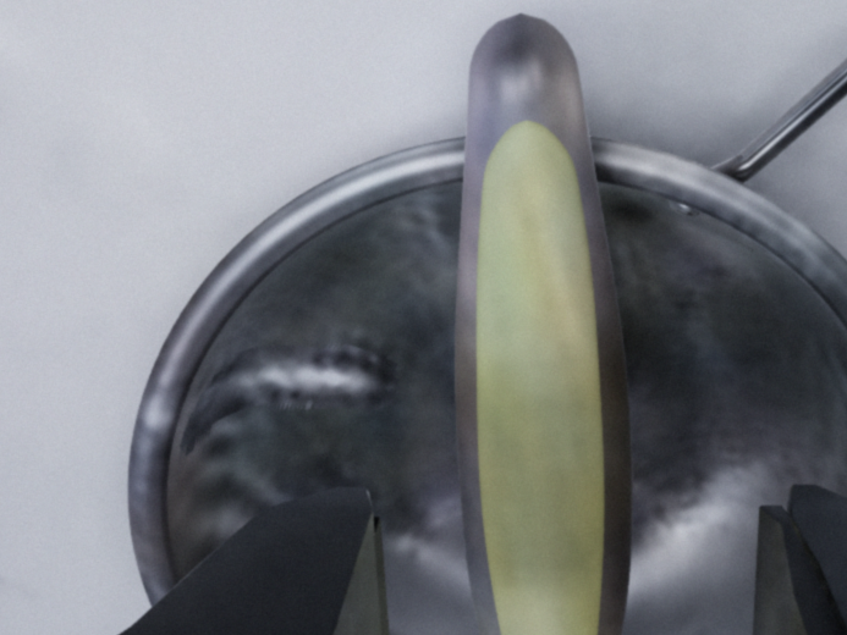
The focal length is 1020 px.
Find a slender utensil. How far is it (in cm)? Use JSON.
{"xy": [554, 291], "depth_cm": 10.3}
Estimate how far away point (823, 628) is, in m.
0.070
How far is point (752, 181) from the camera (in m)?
0.137
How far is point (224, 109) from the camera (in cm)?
13.4
